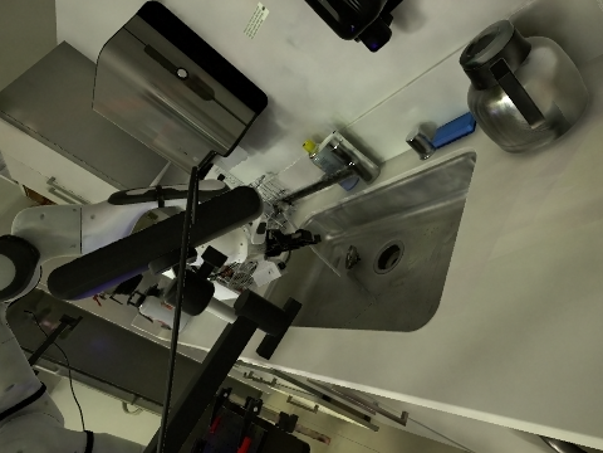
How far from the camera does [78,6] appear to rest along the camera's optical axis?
3.625ft

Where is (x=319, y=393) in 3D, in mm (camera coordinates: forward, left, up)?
(1347, -74, -618)

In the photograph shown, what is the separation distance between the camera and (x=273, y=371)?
1286 mm

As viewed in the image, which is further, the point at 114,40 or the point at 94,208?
the point at 114,40

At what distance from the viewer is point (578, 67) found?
610 millimetres

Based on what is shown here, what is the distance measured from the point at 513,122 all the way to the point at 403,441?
137.5 centimetres

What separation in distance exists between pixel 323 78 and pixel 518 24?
1.484ft

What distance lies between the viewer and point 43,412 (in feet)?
2.525

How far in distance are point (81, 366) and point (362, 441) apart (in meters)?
1.552

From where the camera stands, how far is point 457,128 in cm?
78.4

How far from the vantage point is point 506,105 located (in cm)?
53.5

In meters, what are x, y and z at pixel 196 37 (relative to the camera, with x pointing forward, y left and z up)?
(0.982, 0.267, 0.493)

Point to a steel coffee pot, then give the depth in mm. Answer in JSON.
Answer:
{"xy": [518, 93], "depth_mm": 494}

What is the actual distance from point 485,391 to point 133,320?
2065mm

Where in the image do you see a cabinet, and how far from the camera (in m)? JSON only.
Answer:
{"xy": [23, 150], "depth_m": 1.314}

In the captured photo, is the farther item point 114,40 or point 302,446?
point 114,40

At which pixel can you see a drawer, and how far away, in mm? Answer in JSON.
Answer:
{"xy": [287, 379], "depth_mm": 1295}

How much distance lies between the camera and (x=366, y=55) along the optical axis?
2.658 ft

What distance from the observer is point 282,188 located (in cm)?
143.5

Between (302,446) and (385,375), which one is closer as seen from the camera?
(385,375)
